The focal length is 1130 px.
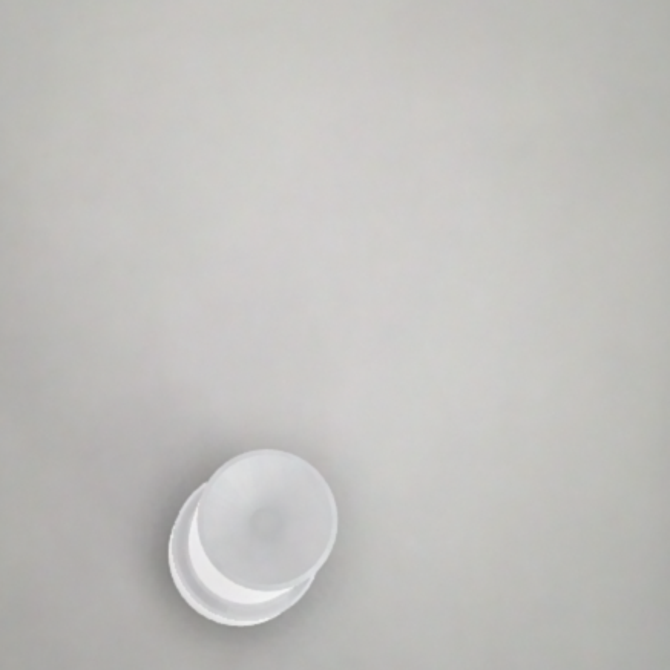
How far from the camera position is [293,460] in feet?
0.390

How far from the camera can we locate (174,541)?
0.140m

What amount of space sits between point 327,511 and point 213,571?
14mm

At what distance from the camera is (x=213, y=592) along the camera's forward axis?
137 mm

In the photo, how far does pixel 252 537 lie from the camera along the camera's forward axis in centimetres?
11.9

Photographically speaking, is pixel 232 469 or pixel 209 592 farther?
pixel 209 592

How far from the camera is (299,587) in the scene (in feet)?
0.462

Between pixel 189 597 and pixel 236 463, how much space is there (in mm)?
32

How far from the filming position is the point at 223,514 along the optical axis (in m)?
0.117

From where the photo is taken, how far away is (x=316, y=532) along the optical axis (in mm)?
118

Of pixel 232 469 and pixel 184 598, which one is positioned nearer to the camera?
pixel 232 469

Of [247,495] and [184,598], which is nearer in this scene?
[247,495]

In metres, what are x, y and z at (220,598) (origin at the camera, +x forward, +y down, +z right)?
(0.138, 0.032, -0.014)

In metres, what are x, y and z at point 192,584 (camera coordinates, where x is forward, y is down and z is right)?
(0.139, 0.031, -0.018)

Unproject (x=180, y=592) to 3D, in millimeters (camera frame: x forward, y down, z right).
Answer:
(149, 34, -21)

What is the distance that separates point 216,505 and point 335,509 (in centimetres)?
1.2

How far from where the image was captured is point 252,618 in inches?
5.48

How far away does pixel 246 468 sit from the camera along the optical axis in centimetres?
11.8
